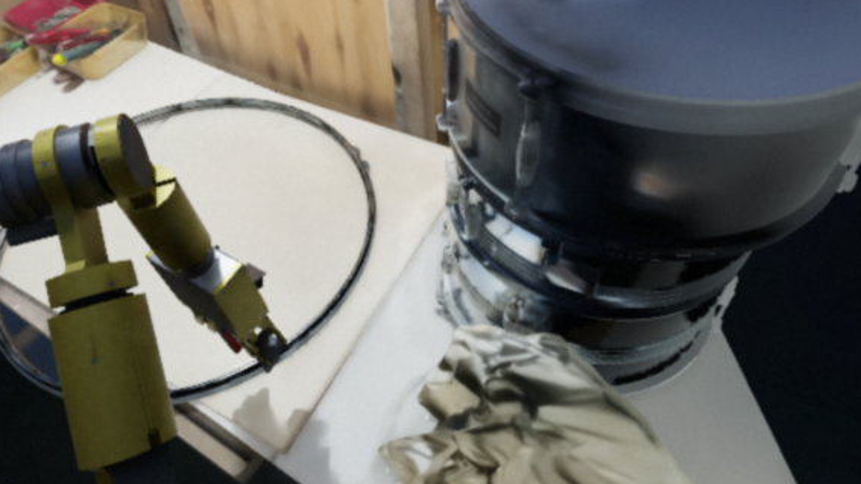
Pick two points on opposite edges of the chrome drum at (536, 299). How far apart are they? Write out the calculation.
True size ≈ 34.2 cm
Endpoints: (440, 277), (707, 339)
Size in the image = √((707 - 440)² + (339 - 277)²) = 274 px
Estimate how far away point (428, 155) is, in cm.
107.0
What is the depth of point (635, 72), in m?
0.45
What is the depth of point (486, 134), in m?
0.57
